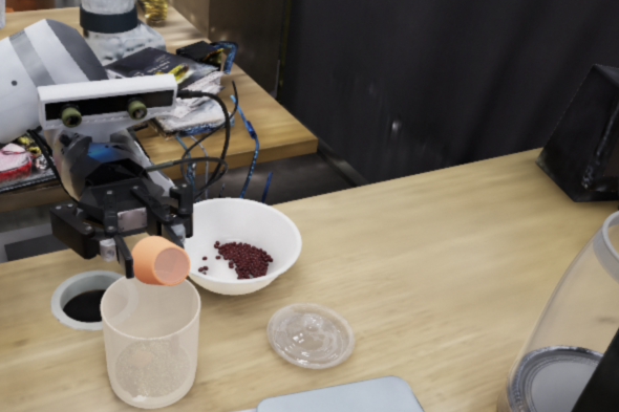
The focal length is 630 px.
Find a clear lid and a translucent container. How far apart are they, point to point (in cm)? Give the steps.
Clear lid: pixel (320, 330), depth ≈ 64.1 cm
Translucent container: pixel (172, 376), depth ≈ 56.1 cm
Gap in the image plane ≈ 14.4 cm
Depth gap = 64.1 − 56.1 = 8.0 cm
Distance = √(gap in the image plane² + depth gap²) = √(14.4² + 8.0²) = 16.5 cm
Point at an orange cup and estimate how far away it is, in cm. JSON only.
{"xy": [170, 260], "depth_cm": 48.0}
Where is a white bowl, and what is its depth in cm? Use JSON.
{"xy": [230, 221], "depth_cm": 78.9}
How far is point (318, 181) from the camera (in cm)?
233.0
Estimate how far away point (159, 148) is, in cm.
114.3
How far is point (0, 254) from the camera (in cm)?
179.9
